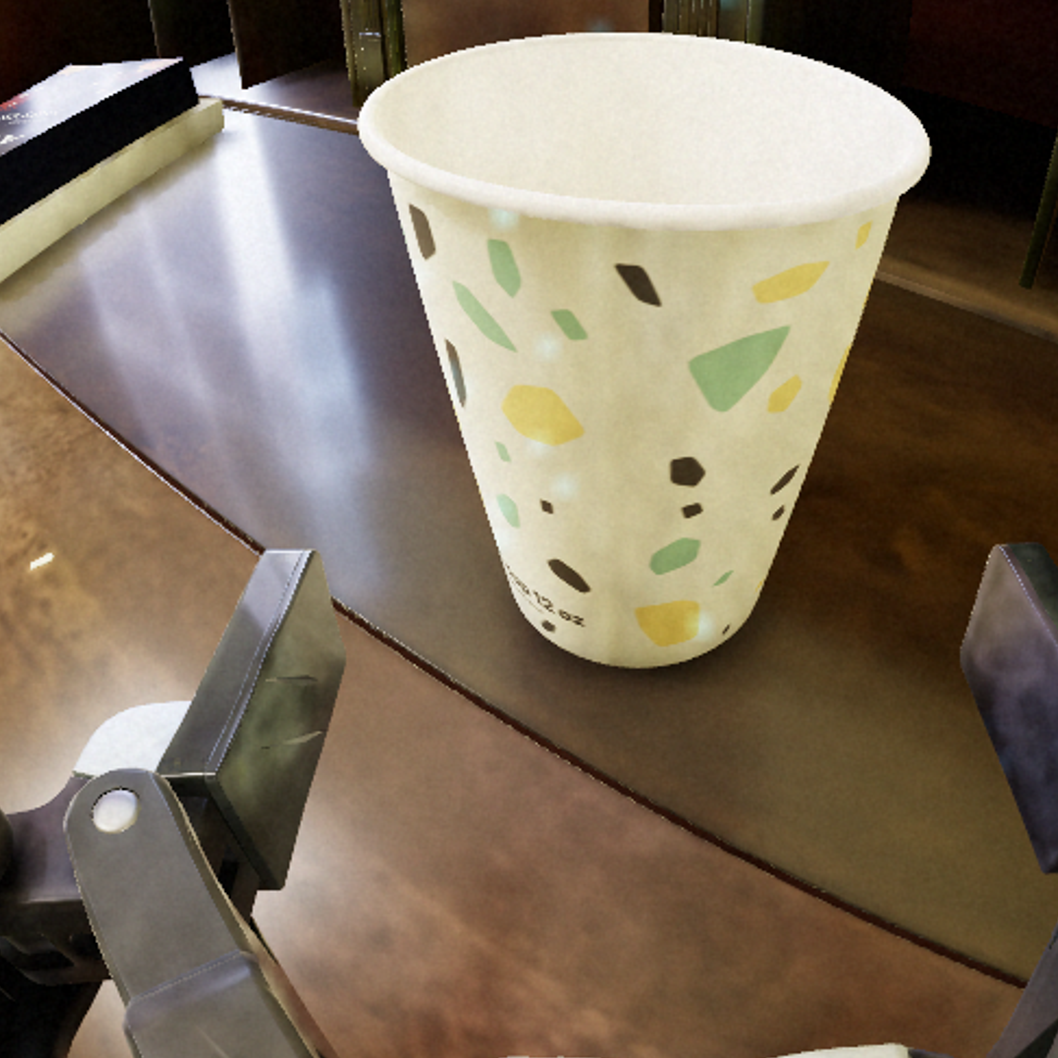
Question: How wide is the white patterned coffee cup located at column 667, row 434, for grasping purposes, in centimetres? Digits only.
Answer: 7

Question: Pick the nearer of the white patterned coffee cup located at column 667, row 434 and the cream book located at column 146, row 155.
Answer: white patterned coffee cup

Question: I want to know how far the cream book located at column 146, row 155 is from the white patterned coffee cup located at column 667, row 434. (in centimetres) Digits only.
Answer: 40

